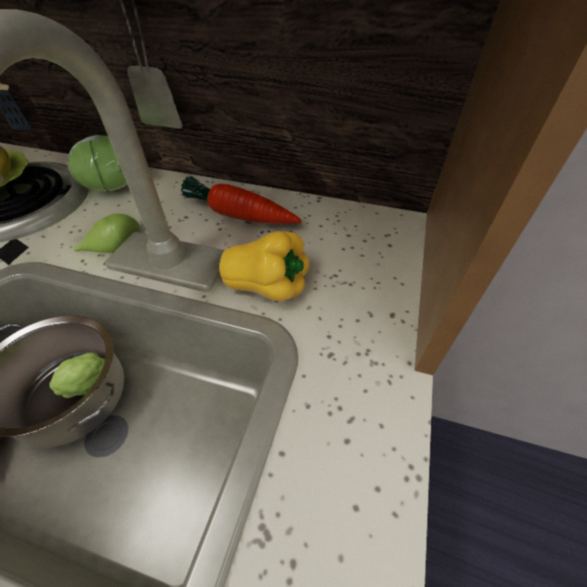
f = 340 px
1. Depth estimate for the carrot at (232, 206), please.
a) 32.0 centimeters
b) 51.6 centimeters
a
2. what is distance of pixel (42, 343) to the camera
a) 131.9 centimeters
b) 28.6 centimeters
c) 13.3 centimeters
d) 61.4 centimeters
b
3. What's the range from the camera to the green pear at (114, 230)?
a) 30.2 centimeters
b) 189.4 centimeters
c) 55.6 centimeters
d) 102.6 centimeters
a
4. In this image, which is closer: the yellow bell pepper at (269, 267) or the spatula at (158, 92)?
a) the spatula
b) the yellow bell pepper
b
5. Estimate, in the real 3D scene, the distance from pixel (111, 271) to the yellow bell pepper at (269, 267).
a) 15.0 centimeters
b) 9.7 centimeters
a
